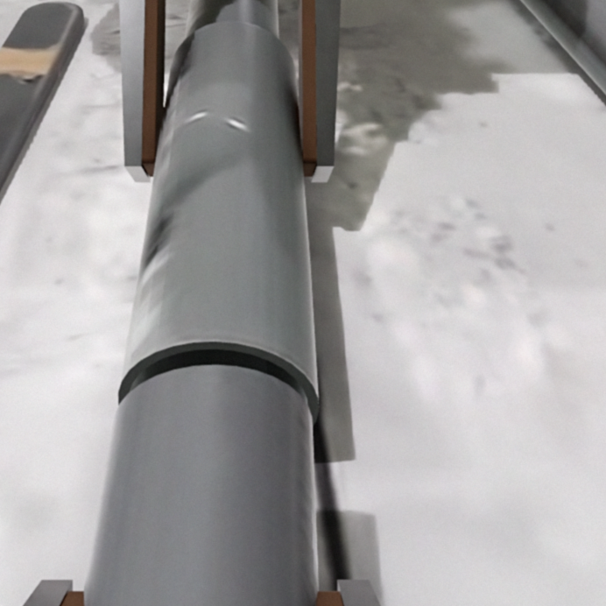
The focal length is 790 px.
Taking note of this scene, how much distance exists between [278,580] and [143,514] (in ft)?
0.056

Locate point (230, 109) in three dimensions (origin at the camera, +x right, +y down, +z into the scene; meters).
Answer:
(-0.015, -0.041, 0.162)

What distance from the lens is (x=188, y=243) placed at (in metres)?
0.134

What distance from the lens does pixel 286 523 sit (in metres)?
0.093

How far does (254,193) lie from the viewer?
0.145 metres

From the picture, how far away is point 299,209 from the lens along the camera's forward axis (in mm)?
153

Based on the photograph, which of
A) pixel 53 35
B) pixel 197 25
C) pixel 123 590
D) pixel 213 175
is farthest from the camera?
pixel 53 35

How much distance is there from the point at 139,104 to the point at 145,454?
3.84 inches

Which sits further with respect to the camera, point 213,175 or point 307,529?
point 213,175

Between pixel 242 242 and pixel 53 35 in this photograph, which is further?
pixel 53 35

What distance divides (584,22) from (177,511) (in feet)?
0.664

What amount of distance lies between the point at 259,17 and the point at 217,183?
0.082 meters

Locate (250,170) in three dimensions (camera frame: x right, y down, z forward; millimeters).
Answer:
(-10, -25, 149)

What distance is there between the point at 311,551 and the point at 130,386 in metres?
0.045

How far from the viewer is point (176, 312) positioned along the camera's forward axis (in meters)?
0.124

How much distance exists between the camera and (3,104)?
0.700 ft

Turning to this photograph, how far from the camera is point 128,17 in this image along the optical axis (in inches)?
6.72

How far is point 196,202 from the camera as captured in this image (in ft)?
0.465

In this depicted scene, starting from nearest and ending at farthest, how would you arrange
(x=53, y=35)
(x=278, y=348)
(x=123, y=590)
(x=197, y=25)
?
(x=123, y=590), (x=278, y=348), (x=197, y=25), (x=53, y=35)

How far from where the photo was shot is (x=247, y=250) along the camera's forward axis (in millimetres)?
133

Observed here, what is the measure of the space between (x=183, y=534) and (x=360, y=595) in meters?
0.022

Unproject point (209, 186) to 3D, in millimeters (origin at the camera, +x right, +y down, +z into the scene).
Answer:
(-17, -22, 144)
